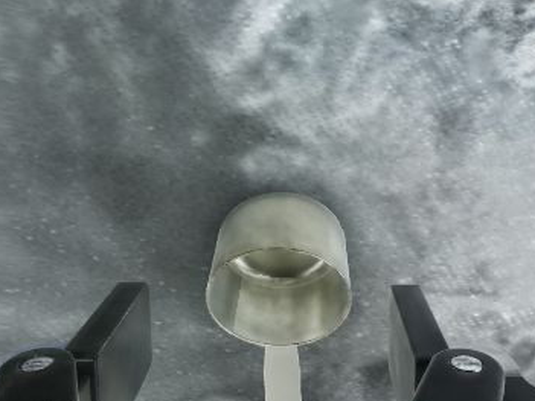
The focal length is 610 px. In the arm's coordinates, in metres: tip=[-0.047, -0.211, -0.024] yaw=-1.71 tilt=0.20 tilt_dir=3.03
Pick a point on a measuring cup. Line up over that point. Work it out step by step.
Measuring cup: at (287, 264)
Spot straight below the gripper: (278, 228)
Gap right in the image ≈ 0.002 m
Gap up in the image ≈ -0.015 m
Image right, in the arm's axes = (cos(yaw), sin(yaw)) = (cos(-1.71), sin(-1.71)) = (-0.139, -0.990)
Image up, in the arm's axes = (-sin(yaw), cos(yaw)) = (0.990, -0.139)
Move = gap right * image right + gap up * image up = 0.002 * (-0.139, -0.990) + (-0.015) * (0.990, -0.139) = (-0.015, 0.000) m
New position = tip + move = (-0.047, -0.211) + (-0.015, 0.000) = (-0.062, -0.211) m
Distance to move = sqrt((-0.015)^2 + 0.000^2) = 0.015 m
Already lined up (within 0.02 m)? 0.015 < 0.02, so yes
